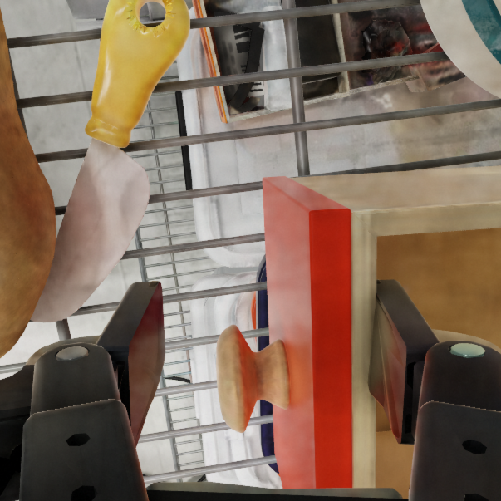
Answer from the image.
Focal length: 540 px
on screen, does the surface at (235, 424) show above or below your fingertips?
below
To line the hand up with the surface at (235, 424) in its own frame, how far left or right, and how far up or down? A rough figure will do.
1 cm to the left, 4 cm down
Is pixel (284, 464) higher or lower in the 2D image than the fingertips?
lower
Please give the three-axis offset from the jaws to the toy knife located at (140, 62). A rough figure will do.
4 cm to the left, 6 cm up, 7 cm forward
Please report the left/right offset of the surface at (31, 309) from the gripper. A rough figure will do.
8 cm to the left
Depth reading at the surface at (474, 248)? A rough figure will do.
about 21 cm
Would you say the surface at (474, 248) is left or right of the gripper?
right
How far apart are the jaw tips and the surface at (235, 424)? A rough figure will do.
about 4 cm
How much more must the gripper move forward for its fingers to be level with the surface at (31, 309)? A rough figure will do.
about 5 cm
